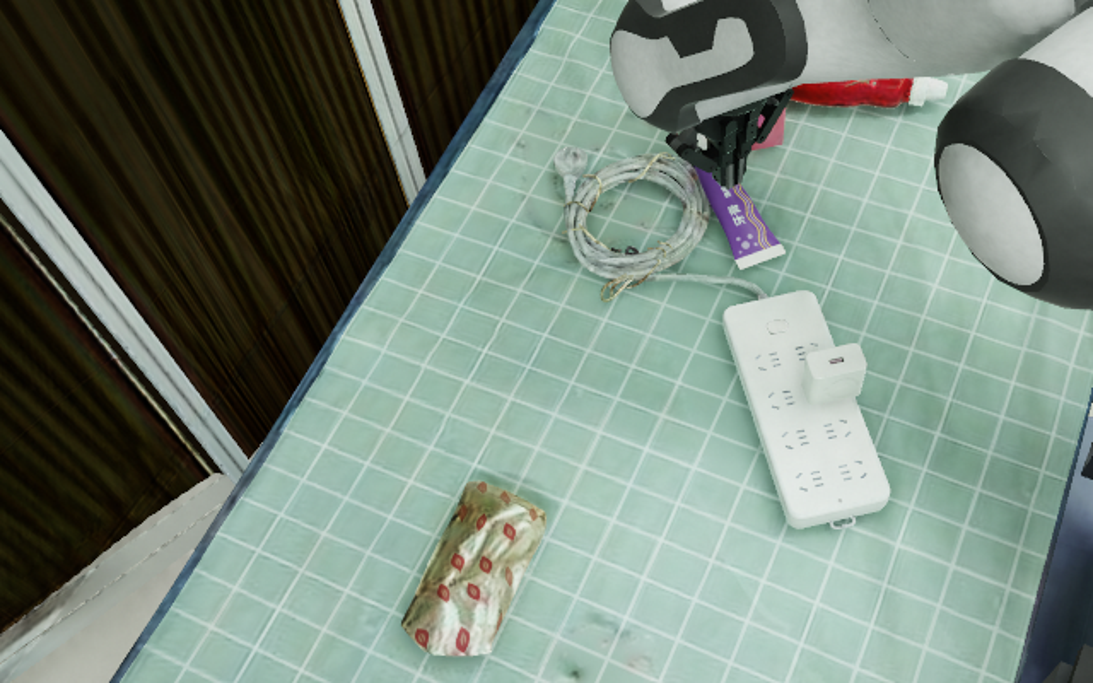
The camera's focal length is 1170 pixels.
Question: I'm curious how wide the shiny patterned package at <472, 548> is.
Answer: Just about 3.2 inches.

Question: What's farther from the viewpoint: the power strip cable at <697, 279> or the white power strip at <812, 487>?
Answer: That would be the power strip cable.

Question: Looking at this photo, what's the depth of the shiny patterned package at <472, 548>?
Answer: The shiny patterned package at <472, 548> sits about 40.9 inches away.

